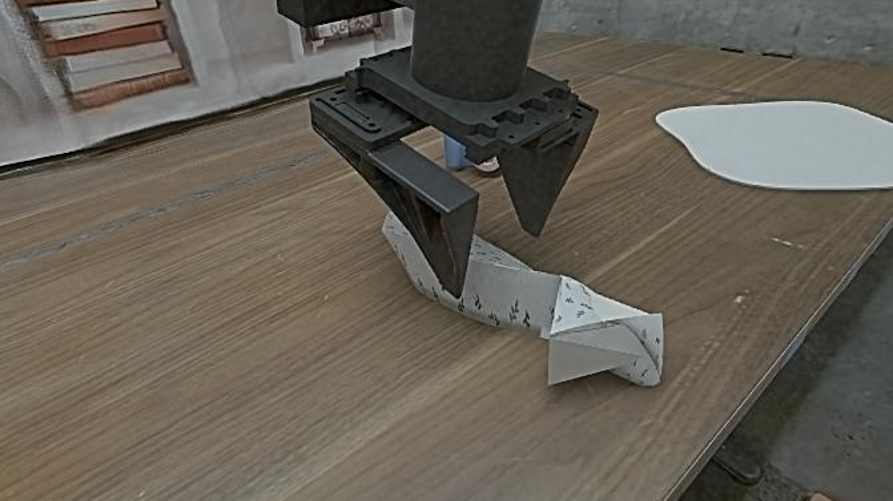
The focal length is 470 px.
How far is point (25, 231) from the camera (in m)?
0.453
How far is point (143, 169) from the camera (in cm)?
56.4
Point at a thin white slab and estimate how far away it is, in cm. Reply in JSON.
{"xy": [732, 134], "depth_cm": 50.1}
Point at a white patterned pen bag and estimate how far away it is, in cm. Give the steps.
Pixel: (527, 293)
Edges: (402, 263), (661, 373)
Size in pixels = √((661 − 402)² + (373 − 263)²) = 281 px
Physical size ≈ 16.7 cm
Distance from the camera = focal length × physical size ÷ size in pixels = 470 × 16.7 ÷ 281 = 27.9 cm
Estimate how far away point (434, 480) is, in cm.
21.5
